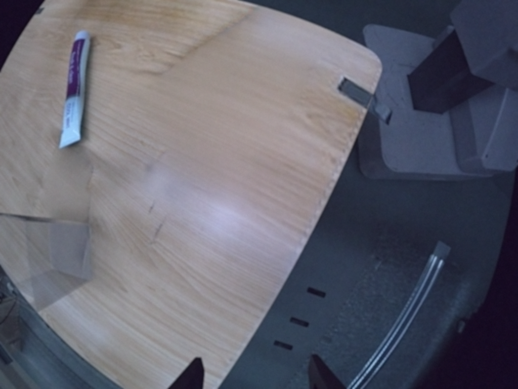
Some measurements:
> Could you tell me how far to the left or right the spot at (67, 98) is from the fingers?
left by 27.0 centimeters
> left/right + up/down from the tool axis to the plastic box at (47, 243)
left by 21.9 centimeters, up by 1.2 centimeters
> L/R offset to the spot at (81, 107) from the tips?
left by 24.4 centimeters
> Do I correct left or right to get aligned with the spot at (68, 86)?
left
> Find the gripper-frame vertical offset from the pointing axis to the spot at (81, 107).
up by 16.0 centimeters
